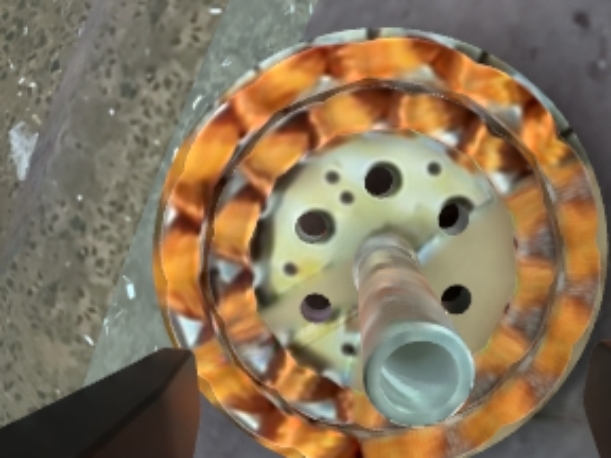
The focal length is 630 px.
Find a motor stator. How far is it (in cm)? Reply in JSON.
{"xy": [353, 363], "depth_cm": 16.3}
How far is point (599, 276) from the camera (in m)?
0.16
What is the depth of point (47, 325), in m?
1.35
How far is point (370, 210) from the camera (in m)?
0.16
